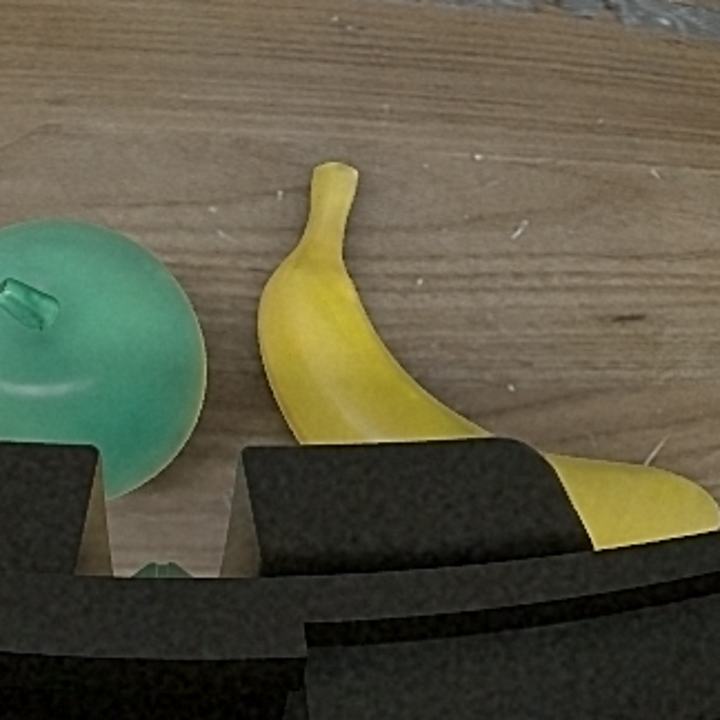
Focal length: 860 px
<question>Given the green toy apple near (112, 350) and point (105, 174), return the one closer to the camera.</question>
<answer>The green toy apple near (112, 350).</answer>
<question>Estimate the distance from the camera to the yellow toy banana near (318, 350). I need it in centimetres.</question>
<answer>23.0 cm.</answer>
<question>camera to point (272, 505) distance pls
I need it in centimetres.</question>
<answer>4.8 cm.</answer>
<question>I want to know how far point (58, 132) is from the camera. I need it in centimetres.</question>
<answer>25.9 cm.</answer>
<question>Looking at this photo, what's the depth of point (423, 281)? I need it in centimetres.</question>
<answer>27.6 cm.</answer>
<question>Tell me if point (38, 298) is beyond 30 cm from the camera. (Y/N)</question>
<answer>N.</answer>
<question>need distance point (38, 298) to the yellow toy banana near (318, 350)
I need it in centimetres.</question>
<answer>8.3 cm.</answer>
